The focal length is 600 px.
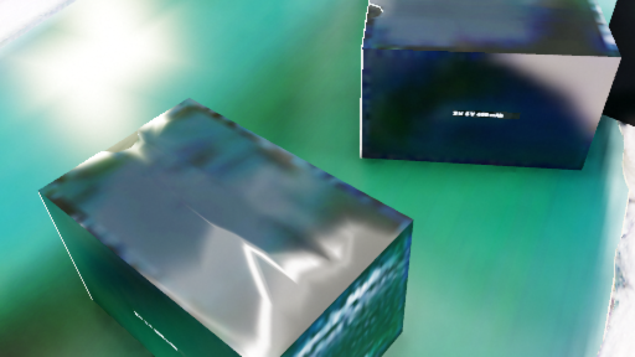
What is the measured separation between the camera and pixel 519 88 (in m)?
0.28

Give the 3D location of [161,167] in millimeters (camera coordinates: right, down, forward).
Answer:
(-58, -4, 224)

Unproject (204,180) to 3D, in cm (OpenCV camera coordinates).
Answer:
(-4.1, 0.1, 21.8)

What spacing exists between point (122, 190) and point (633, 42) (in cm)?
26.1

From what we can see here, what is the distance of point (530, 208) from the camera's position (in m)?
0.30

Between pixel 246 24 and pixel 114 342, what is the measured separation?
0.27 m

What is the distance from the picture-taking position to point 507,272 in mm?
269

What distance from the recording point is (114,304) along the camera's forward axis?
0.24 m

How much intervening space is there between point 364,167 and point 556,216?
0.324 ft

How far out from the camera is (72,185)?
221mm

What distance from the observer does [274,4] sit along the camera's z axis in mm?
462

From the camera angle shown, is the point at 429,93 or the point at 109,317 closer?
the point at 109,317

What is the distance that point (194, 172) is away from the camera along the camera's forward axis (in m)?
0.22

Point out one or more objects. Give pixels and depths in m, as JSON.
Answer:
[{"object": "closed black box", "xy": [236, 263], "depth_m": 0.190}]

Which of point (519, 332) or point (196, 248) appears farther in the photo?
point (519, 332)

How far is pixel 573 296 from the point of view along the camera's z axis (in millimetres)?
258

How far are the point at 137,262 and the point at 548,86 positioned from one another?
0.20 meters

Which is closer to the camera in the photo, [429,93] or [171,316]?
[171,316]
